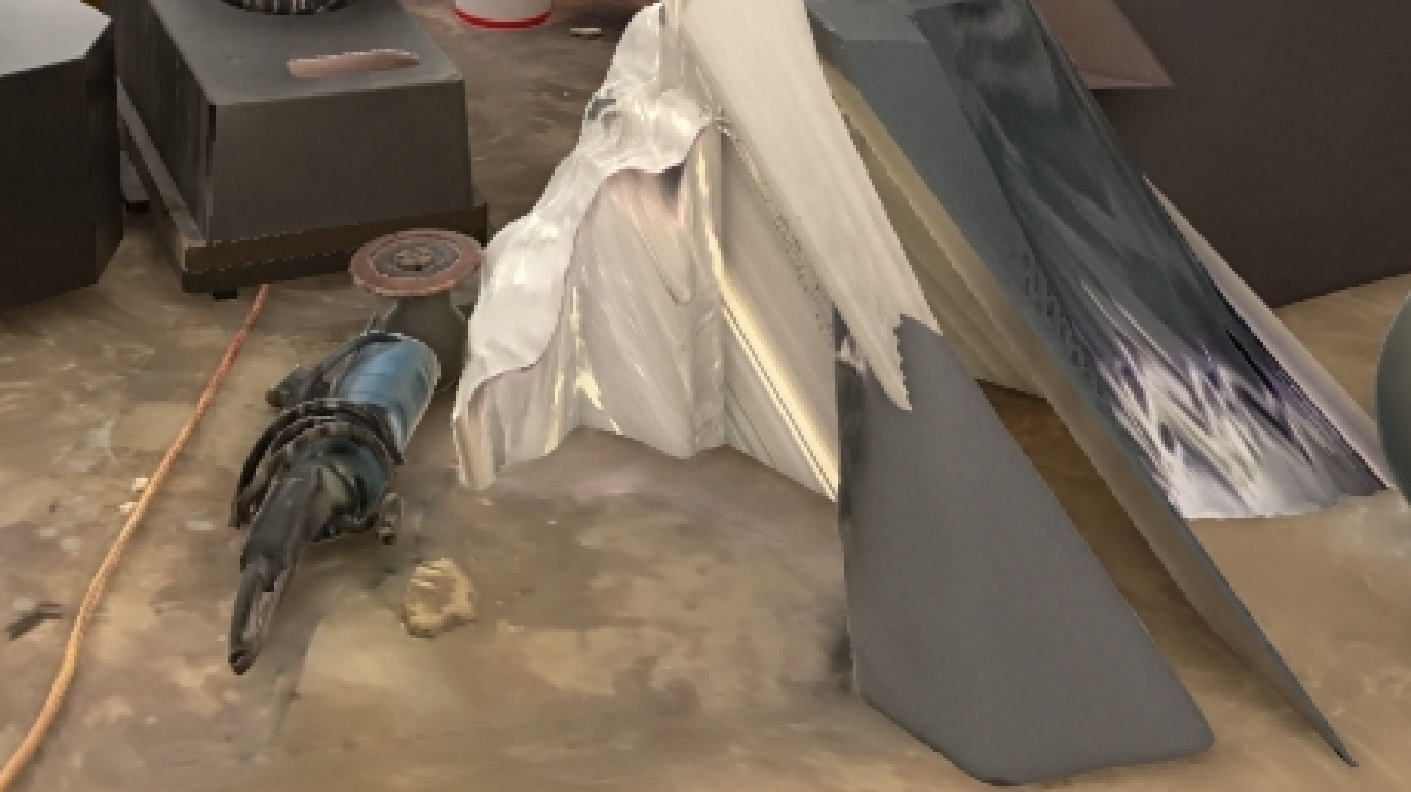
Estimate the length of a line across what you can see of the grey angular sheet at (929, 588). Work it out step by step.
Physical size ≈ 17.6 cm
Edges: (850, 643), (1056, 501)
Size in the image = √((1056 - 850)² + (643 - 501)²) = 250 px
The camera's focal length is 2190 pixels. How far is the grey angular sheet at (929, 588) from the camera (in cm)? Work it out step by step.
Depth = focal length · physical size / size in the image = 2190 · 17.6 / 250 = 154.2 cm
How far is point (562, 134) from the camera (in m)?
2.346
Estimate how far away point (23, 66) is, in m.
1.759
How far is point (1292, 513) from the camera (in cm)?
181.9
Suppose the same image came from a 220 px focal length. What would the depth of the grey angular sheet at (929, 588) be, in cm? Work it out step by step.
Depth = focal length · physical size / size in the image = 220 · 17.6 / 250 = 15.5 cm
